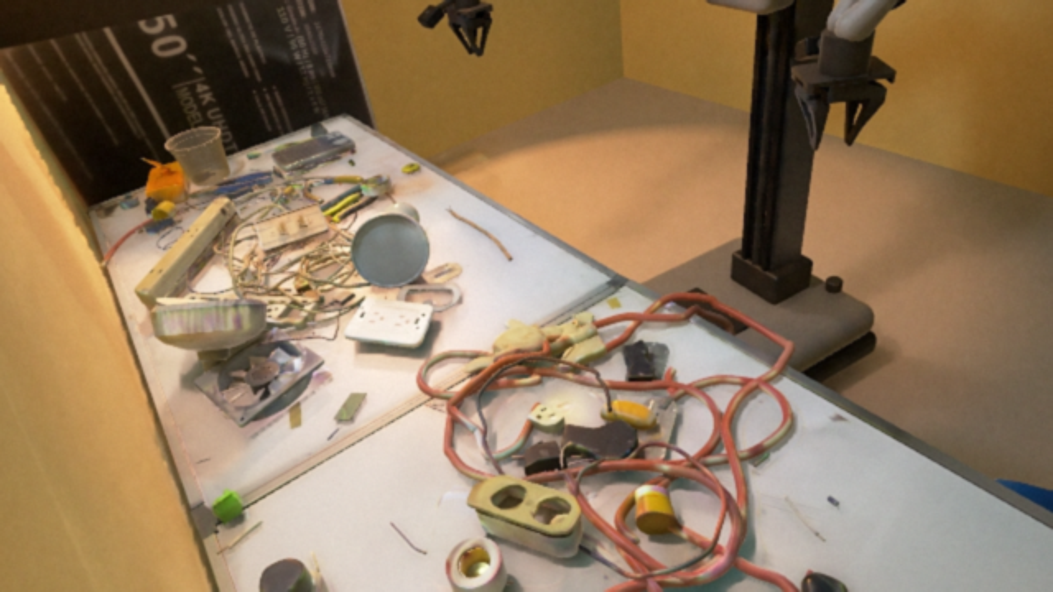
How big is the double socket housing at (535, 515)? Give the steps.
Real size ≈ 10.8 cm
Edge pixels: (469, 494), (582, 531)
Size in pixels = √((582 − 469)² + (531 − 494)²) = 119 px
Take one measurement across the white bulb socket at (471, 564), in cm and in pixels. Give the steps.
Real size ≈ 5.0 cm
Edge pixels: (446, 564), (505, 564)
Size in pixels = 505 − 446 = 59 px
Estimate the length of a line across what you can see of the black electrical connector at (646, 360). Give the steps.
Real size ≈ 5.1 cm
Edge pixels: (623, 360), (667, 360)
Size in pixels = 667 − 623 = 44 px
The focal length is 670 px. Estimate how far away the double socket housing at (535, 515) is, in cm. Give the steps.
Depth = focal length × real size ÷ size in pixels = 670 × 10.8 ÷ 119 = 60.8 cm
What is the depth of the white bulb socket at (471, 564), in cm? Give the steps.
Depth = focal length × real size ÷ size in pixels = 670 × 5.0 ÷ 59 = 56.8 cm
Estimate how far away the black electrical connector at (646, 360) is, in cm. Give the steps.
Depth = focal length × real size ÷ size in pixels = 670 × 5.1 ÷ 44 = 77.7 cm
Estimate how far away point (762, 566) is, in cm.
55.3
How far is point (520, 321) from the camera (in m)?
0.859
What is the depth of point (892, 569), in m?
0.534
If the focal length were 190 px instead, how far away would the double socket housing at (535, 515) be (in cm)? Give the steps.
Depth = focal length × real size ÷ size in pixels = 190 × 10.8 ÷ 119 = 17.2 cm
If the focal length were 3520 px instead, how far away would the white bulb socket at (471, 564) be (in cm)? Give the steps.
Depth = focal length × real size ÷ size in pixels = 3520 × 5.0 ÷ 59 = 298.3 cm
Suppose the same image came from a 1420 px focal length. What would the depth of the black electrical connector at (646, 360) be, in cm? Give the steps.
Depth = focal length × real size ÷ size in pixels = 1420 × 5.1 ÷ 44 = 164.6 cm
